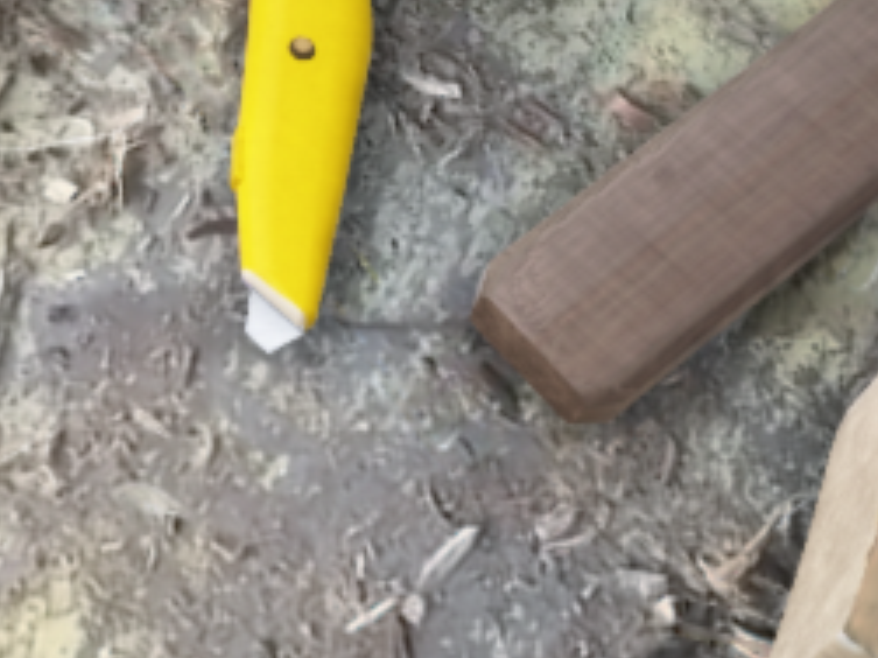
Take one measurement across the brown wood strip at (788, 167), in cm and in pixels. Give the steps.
Physical size ≈ 4.9 cm
Endpoints: (722, 84), (842, 234)
Size in the image = sqrt((842 - 722)^2 + (234 - 84)^2) = 192 px
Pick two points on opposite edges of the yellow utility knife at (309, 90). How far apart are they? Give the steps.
Physical size ≈ 3.1 cm
Endpoints: (241, 85), (363, 94)
Size in the image = sqrt((363 - 241)^2 + (94 - 85)^2) = 122 px
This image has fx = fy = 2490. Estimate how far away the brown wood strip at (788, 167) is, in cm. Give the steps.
Distance = focal length * physical size / size in the image = 2490 * 4.9 / 192 = 63.5 cm
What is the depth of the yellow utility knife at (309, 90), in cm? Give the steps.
Distance = focal length * physical size / size in the image = 2490 * 3.1 / 122 = 63.3 cm
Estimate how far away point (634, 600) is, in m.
0.595
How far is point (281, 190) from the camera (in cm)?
60.8
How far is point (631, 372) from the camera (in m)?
0.599
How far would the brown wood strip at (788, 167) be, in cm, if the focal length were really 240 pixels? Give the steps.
Distance = focal length * physical size / size in the image = 240 * 4.9 / 192 = 6.1 cm
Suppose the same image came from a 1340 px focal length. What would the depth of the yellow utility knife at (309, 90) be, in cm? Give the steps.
Distance = focal length * physical size / size in the image = 1340 * 3.1 / 122 = 34.0 cm
